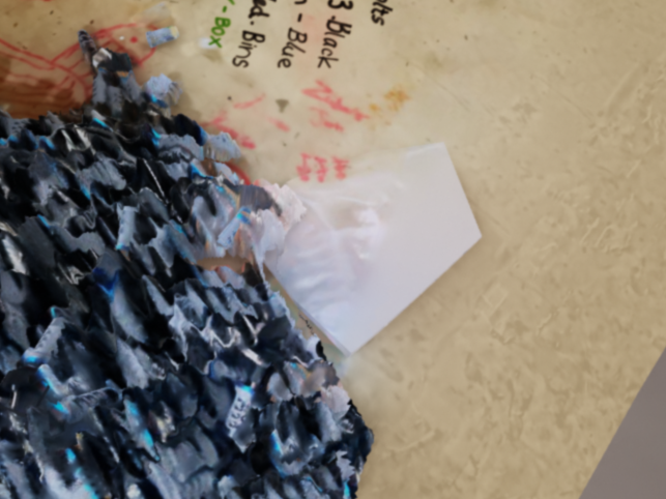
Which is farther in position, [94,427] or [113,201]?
[113,201]

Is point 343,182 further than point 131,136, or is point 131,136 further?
point 343,182

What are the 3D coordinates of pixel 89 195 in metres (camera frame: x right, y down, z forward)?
(-0.166, -0.037, 0.429)

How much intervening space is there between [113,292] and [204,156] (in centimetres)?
15.4

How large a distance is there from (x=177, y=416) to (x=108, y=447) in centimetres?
4.3

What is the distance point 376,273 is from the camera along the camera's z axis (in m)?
0.49

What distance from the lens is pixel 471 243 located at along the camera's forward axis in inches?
20.15

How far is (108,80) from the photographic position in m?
0.50

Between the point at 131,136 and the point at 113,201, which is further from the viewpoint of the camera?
the point at 131,136

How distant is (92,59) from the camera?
0.50 m

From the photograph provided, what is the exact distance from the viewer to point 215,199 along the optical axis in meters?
0.45

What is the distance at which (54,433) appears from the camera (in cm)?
34.2

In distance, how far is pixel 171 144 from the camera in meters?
0.47

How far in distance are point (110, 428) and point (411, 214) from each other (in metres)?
0.28

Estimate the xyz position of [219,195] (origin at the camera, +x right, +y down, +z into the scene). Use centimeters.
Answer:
(-8.1, -3.9, 45.1)

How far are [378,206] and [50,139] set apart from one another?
24.8cm

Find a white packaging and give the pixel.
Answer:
(389, 253)

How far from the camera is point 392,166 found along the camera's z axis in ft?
1.75
